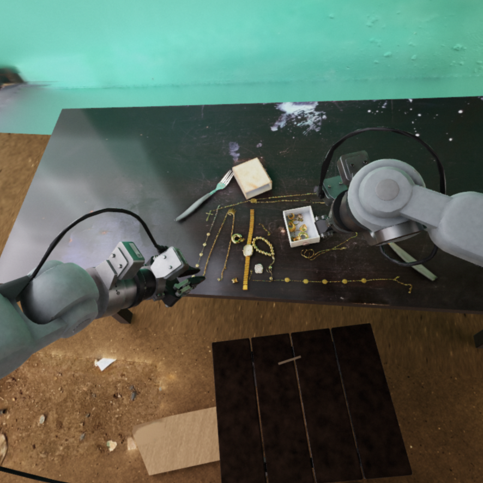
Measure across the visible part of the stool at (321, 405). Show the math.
Real size ≈ 41.9 cm
Opposite edges: (217, 415), (391, 399)
Size in pixels = √((391 − 217)² + (415 − 399)²) = 175 px
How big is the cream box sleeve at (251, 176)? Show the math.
Real size ≈ 8.9 cm
Opposite edges: (244, 162), (260, 193)
Size in pixels = √((260 − 244)² + (193 − 162)²) = 35 px
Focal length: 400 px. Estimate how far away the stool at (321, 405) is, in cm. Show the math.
Distance from the camera = focal length × real size ÷ size in pixels = 400 × 41.9 ÷ 175 = 95.8 cm
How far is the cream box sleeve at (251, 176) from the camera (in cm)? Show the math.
Distance from the camera = focal length × real size ÷ size in pixels = 400 × 8.9 ÷ 35 = 101.7 cm
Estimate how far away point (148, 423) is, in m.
1.363
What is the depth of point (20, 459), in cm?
138.6
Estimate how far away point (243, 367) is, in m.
1.023
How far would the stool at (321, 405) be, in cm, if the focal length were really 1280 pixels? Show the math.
Distance from the camera = focal length × real size ÷ size in pixels = 1280 × 41.9 ÷ 175 = 306.5 cm
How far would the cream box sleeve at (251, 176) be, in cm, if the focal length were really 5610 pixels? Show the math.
Distance from the camera = focal length × real size ÷ size in pixels = 5610 × 8.9 ÷ 35 = 1426.5 cm
